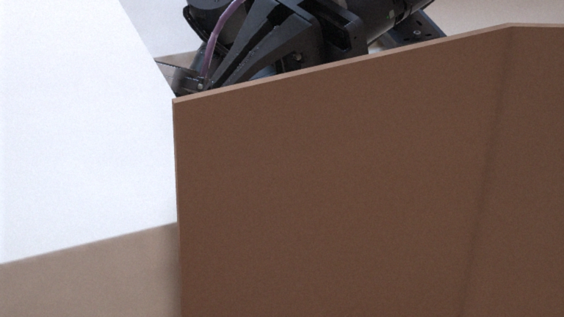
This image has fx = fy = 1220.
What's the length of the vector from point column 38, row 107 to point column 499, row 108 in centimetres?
34.6 cm
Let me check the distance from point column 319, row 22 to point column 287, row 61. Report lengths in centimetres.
3.6 cm
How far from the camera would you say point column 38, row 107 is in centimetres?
93.2 cm
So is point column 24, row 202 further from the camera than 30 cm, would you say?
yes
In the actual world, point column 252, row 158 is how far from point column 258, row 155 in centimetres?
0.4 cm
